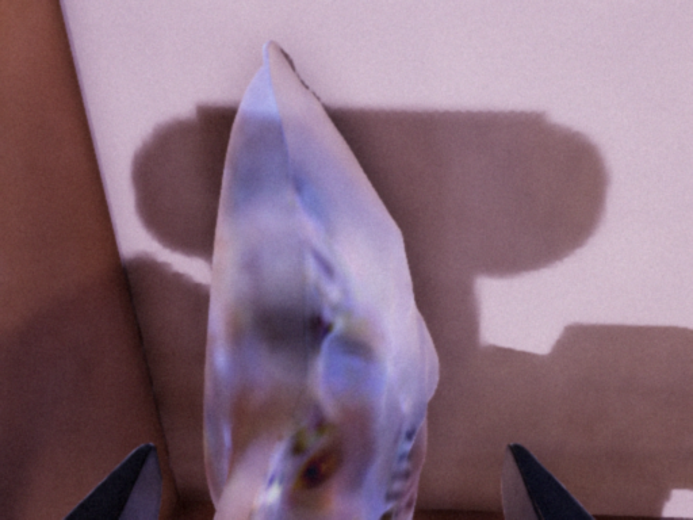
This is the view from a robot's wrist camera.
Let me know the depth of the spot at (x=684, y=75).
(A) 2.8 centimeters (B) 1.5 centimeters (C) 10.4 centimeters (D) 5.4 centimeters
(C) 10.4 centimeters
Which is nearer to the camera, would you say: the spot at (x=110, y=239) or the spot at (x=251, y=271)?
(A) the spot at (x=110, y=239) (B) the spot at (x=251, y=271)
(B) the spot at (x=251, y=271)
Report the depth value at the spot at (x=256, y=20).
(A) 7.3 centimeters (B) 10.5 centimeters
(B) 10.5 centimeters
How far back from the lens is the spot at (x=34, y=180)?
(A) 5.5 centimeters (B) 10.0 centimeters
(B) 10.0 centimeters
In this photo, does the spot at (x=441, y=337) lie less than 18 centimeters from the point the shot was taken from?
(A) Yes (B) No
(A) Yes
